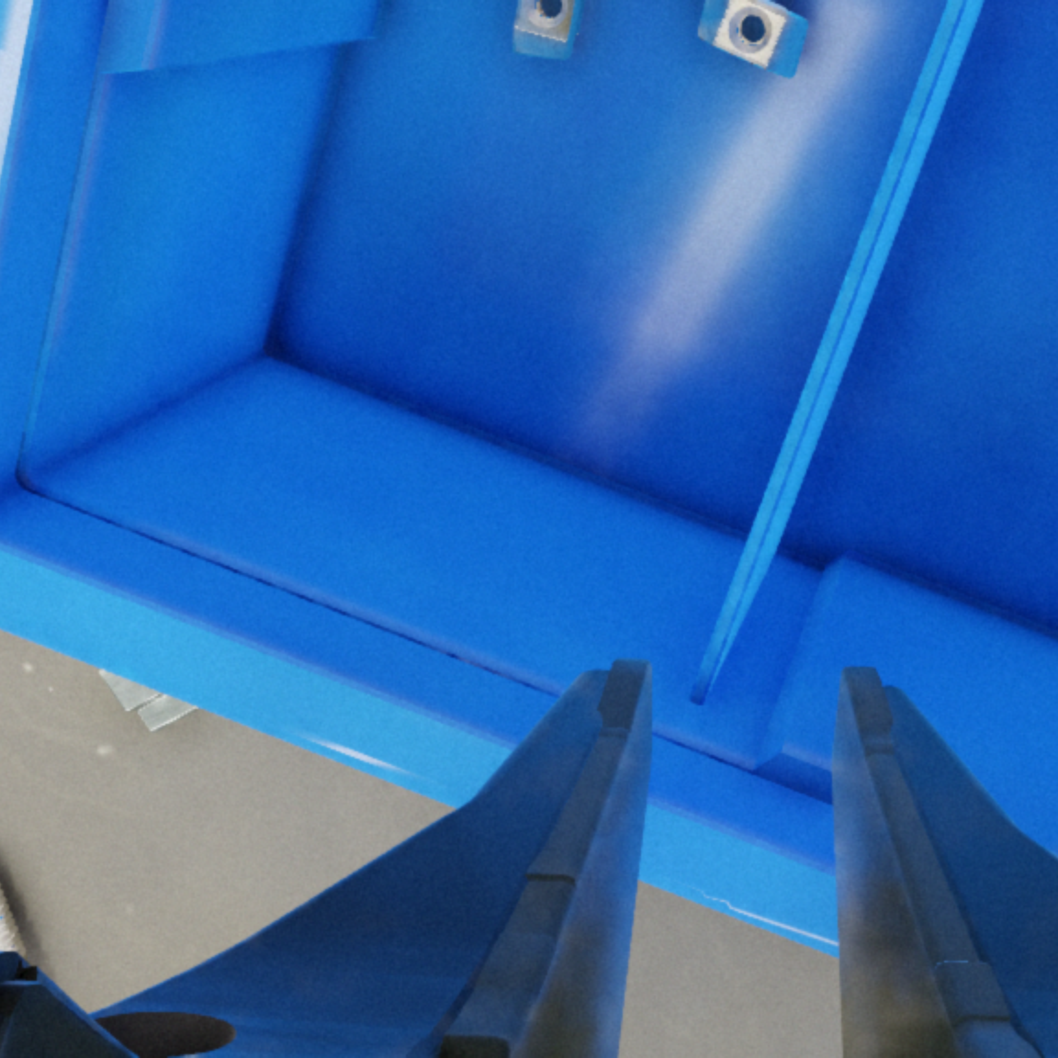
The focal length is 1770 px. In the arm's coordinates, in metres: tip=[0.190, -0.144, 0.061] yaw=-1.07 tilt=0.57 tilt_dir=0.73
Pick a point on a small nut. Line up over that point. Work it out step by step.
Small nut: at (553, 43)
Spot straight below the gripper: (885, 332)
Gap right in the picture ≈ -0.047 m
Gap up in the picture ≈ 0.037 m
Picture right, in the arm's axes = (cos(yaw), sin(yaw)) = (cos(-1.07), sin(-1.07)) = (0.480, -0.877)
Picture up, in the arm's axes = (-sin(yaw), cos(yaw)) = (0.877, 0.480)
Move = gap right * picture right + gap up * picture up = -0.047 * (0.480, -0.877) + 0.037 * (0.877, 0.480) = (0.010, 0.059) m
Goal = tip + move = (0.190, -0.144) + (0.010, 0.059) = (0.200, -0.085) m
Distance to move = sqrt(0.010^2 + 0.059^2) = 0.060 m
Lined up to begin with (within 0.02 m)? 0.060 >= 0.02, so no
